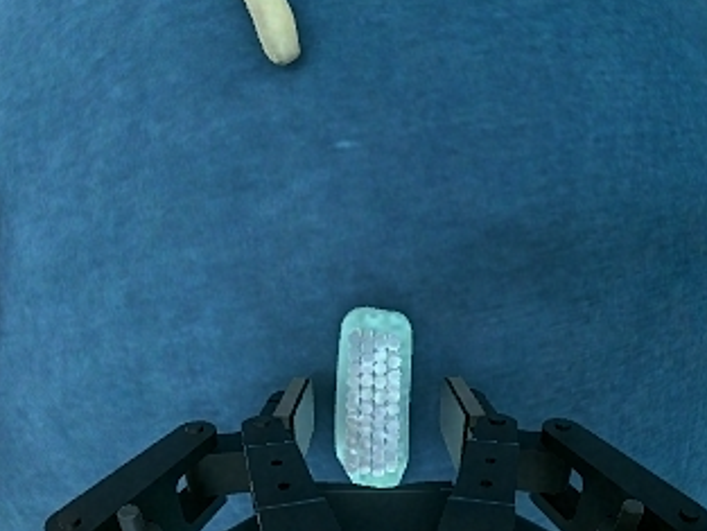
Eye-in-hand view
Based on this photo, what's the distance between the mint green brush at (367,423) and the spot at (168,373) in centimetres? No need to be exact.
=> approximately 9 centimetres
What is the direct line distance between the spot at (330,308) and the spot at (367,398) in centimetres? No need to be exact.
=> approximately 4 centimetres
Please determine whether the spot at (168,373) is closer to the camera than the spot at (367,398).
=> no
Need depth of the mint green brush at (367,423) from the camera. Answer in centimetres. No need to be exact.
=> approximately 14 centimetres
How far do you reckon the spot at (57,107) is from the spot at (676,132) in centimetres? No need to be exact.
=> approximately 30 centimetres
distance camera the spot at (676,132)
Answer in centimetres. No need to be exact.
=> approximately 15 centimetres
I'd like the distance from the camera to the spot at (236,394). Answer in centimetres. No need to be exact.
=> approximately 16 centimetres
